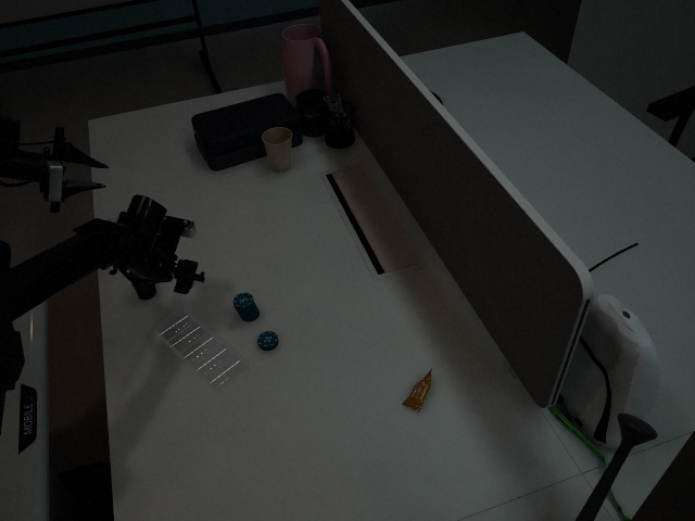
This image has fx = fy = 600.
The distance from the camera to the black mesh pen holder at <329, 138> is 1.6 m.
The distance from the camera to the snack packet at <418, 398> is 1.0 m.
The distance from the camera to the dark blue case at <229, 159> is 1.5 m.
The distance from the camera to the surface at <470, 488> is 0.9 m.
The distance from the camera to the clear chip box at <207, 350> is 1.1 m.
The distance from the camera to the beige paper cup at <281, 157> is 1.5 m.
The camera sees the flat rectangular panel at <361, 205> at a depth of 1.4 m.
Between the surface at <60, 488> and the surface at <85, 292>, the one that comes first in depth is the surface at <60, 488>.
